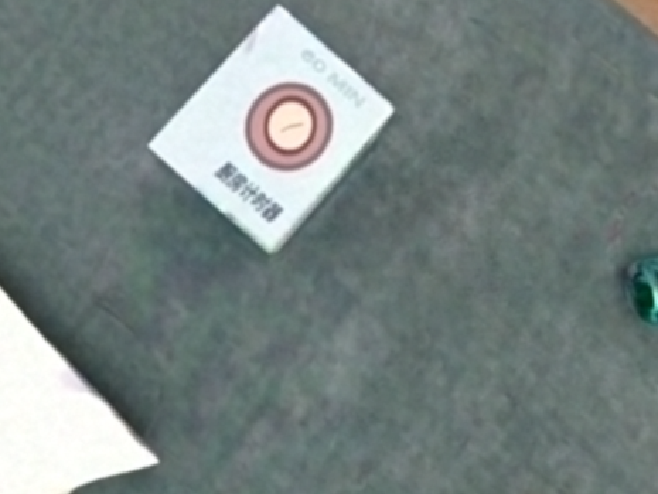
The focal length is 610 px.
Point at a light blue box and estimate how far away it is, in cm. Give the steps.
Position in the image: (275, 163)
Edges: (210, 200), (337, 57)
Size in the image = √((337 − 210)² + (200 − 57)²) = 191 px
True size ≈ 8.6 cm
Distance from the camera = focal length × true size / size in the image = 610 × 8.6 / 191 = 27.5 cm
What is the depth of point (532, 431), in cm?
33.7
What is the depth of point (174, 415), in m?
0.325
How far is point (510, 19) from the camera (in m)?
0.359
